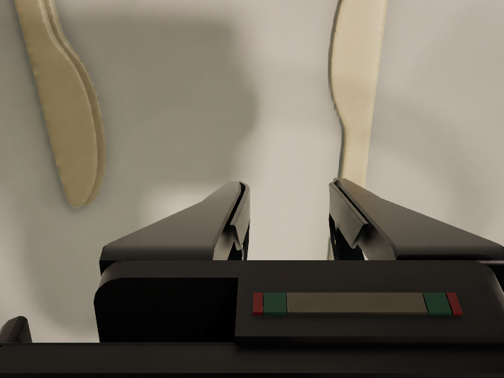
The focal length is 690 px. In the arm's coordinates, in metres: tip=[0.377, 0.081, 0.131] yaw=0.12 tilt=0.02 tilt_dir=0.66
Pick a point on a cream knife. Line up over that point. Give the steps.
Cream knife: at (354, 87)
Where the gripper would land: (282, 121)
Gap right in the image ≈ 0.026 m
Gap up in the image ≈ 0.014 m
Image right, in the arm's axes = (cos(yaw), sin(yaw)) = (cos(0.12), sin(0.12)) = (0.993, 0.120)
Image up, in the arm's axes = (-sin(yaw), cos(yaw)) = (-0.120, 0.993)
Move = gap right * image right + gap up * image up = 0.026 * (0.993, 0.120) + 0.014 * (-0.120, 0.993) = (0.024, 0.017) m
Goal = tip + move = (0.377, 0.081) + (0.024, 0.017) = (0.401, 0.098) m
Distance to move = sqrt(0.024^2 + 0.017^2) = 0.029 m
Lined up before moving (within 0.02 m)? 0.029 >= 0.02, so no
